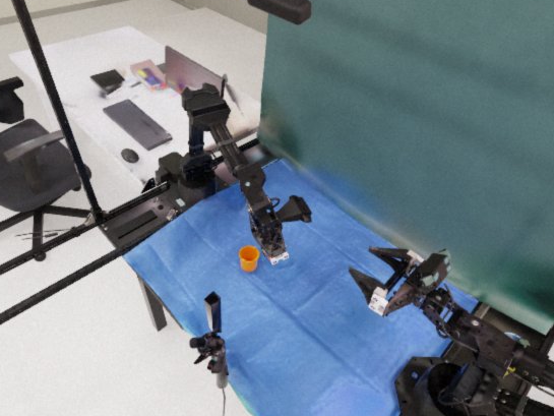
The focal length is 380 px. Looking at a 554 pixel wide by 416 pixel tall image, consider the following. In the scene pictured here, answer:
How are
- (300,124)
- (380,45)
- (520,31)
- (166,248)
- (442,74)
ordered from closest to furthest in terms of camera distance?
1. (520,31)
2. (442,74)
3. (380,45)
4. (166,248)
5. (300,124)

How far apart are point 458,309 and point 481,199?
1.349ft

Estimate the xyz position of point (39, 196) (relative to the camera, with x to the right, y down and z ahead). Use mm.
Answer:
(-1084, -51, 1686)

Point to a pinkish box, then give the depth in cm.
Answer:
(154, 77), 185.8 cm

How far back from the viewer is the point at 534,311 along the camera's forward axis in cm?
104.5

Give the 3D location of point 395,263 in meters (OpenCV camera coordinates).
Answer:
(0.261, 0.123, 0.839)

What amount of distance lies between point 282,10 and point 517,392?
1.006 meters

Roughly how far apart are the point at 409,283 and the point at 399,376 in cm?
31.4

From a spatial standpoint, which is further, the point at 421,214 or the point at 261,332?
the point at 421,214

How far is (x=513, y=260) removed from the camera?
1.023 m

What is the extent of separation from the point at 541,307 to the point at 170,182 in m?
1.182

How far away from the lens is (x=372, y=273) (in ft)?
3.796

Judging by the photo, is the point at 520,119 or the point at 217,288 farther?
the point at 217,288

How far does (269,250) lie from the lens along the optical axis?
3.009 ft

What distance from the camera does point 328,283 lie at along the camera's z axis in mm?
1119

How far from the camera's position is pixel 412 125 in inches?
41.82

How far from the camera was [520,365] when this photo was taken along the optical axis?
644mm

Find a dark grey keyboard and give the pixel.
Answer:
(154,134)

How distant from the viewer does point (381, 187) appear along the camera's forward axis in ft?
4.027
